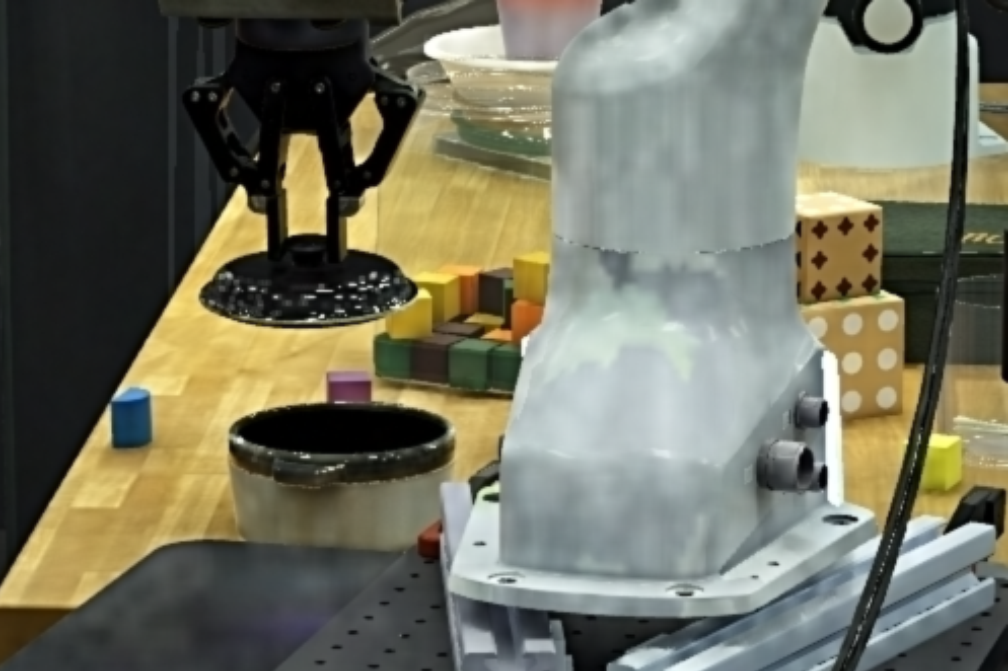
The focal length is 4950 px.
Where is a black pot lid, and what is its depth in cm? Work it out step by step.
Pixel: (236, 294)
Edges: (211, 280), (411, 280)
Apparent size = 411 - 211 = 200 px
True size ≈ 11.3 cm
Depth = focal length × true size / apparent size = 4950 × 11.3 / 200 = 279.7 cm
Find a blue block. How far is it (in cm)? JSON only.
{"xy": [136, 434], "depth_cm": 289.2}
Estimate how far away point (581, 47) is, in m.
2.20
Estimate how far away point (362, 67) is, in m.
2.75
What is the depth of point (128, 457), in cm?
287.5
